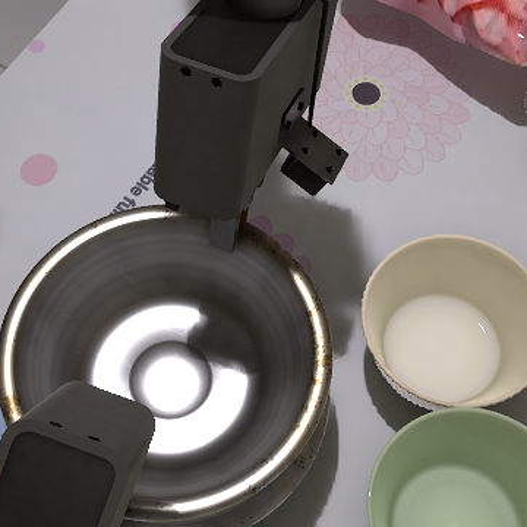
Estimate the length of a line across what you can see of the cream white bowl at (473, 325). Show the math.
Real span ≈ 11.5 cm
Edges: (415, 240), (497, 403)
Span in pixels = √((497 − 415)² + (403 − 240)²) = 182 px
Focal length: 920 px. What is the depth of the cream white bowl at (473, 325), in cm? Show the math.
Depth = focal length × real span ÷ span in pixels = 920 × 11.5 ÷ 182 = 58.1 cm
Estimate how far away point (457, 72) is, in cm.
71.5
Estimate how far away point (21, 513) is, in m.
0.322
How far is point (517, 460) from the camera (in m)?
0.538
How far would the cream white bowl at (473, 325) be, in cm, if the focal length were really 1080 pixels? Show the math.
Depth = focal length × real span ÷ span in pixels = 1080 × 11.5 ÷ 182 = 68.2 cm
